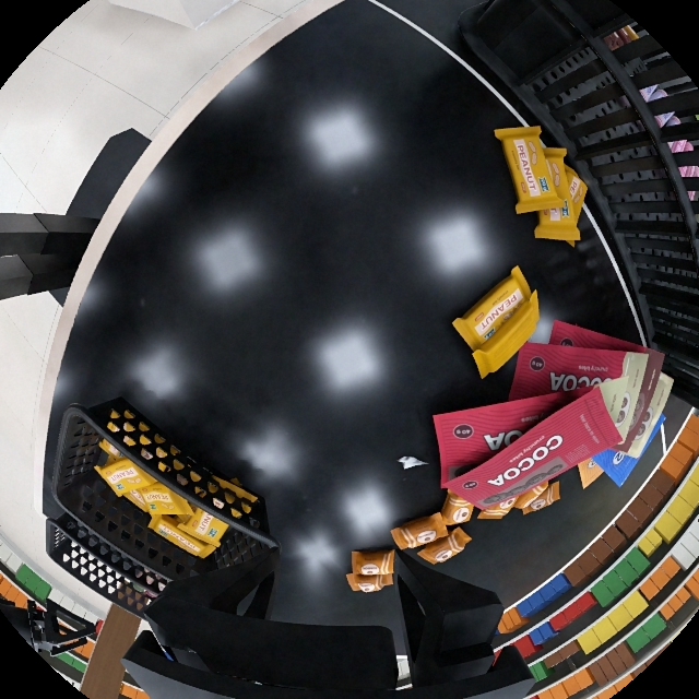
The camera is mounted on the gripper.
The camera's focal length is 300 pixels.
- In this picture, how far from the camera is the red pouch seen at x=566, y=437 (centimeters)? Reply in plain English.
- From the lens, the red pouch seen at x=566, y=437 is about 19.6 cm away.
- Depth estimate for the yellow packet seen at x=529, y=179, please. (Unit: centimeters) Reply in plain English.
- Looking through the camera, the yellow packet seen at x=529, y=179 is about 17.9 cm away.
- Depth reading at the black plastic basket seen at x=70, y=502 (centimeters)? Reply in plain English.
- In camera coordinates, the black plastic basket seen at x=70, y=502 has a depth of 17.6 cm.
